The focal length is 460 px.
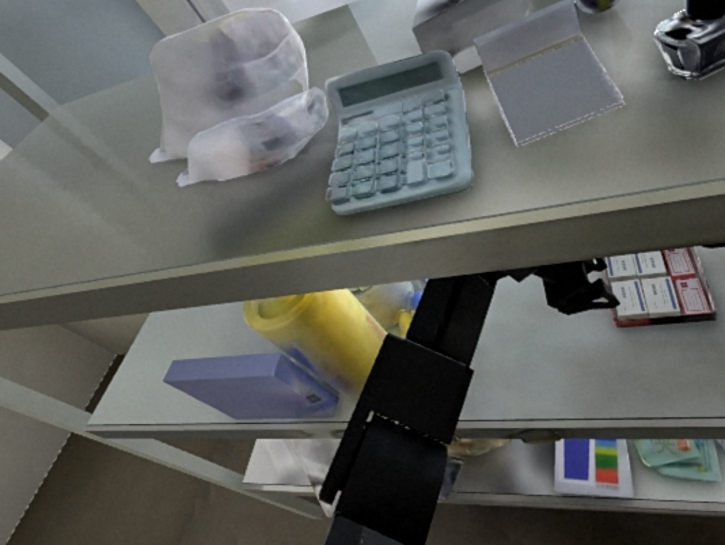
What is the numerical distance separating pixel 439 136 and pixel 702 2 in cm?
20.3

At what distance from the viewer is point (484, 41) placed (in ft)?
1.079

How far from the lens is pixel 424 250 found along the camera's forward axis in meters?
0.340

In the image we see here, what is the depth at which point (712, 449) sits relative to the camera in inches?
34.67

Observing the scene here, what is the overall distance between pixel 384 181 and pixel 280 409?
540mm

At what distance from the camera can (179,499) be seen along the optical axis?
204.7 cm

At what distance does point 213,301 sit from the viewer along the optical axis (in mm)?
477

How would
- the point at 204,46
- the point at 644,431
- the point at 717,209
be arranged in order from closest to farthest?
the point at 717,209
the point at 204,46
the point at 644,431

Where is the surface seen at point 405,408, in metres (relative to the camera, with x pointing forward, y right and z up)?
(0.497, 0.054, -0.127)

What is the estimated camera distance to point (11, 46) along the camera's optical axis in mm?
1139

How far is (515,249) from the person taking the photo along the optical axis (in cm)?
31.6

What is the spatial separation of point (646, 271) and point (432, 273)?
0.443 metres

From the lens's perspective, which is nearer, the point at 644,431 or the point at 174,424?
the point at 644,431

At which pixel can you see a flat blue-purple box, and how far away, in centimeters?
(288, 392), 72.4 centimeters

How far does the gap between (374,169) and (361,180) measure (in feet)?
0.044

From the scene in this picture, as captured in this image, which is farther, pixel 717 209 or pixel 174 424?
pixel 174 424

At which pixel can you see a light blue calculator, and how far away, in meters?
(424, 118), 0.369 meters

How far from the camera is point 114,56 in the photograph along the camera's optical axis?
1.092 metres

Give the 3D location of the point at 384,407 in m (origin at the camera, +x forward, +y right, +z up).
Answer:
(0.498, 0.034, -0.124)
